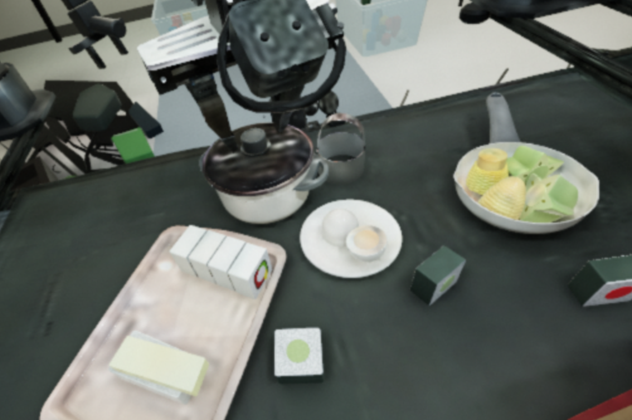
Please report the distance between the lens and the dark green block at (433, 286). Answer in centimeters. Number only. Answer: 28.3
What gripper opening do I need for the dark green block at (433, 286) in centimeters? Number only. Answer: 4.9
